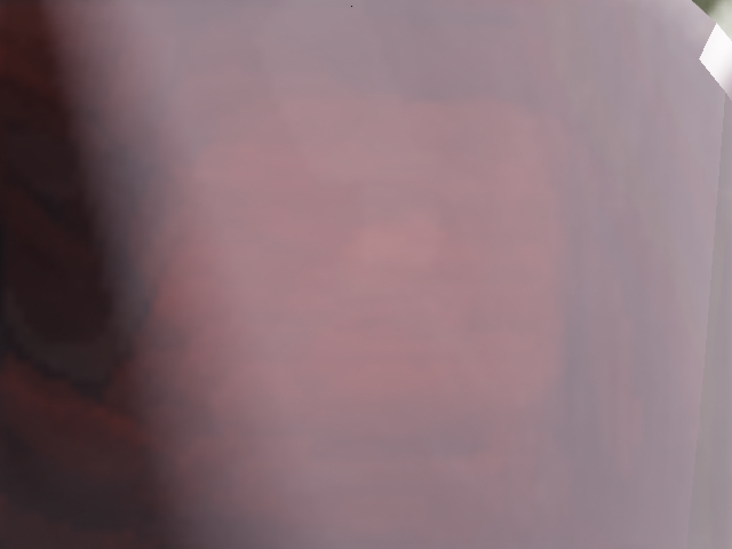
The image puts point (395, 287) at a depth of 83.0 centimeters.
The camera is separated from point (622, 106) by 74.1 centimeters.
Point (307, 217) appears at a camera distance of 82.7 centimeters.
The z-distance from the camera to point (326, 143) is 80.8 centimeters.
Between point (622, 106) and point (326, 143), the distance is 11.9 centimeters.
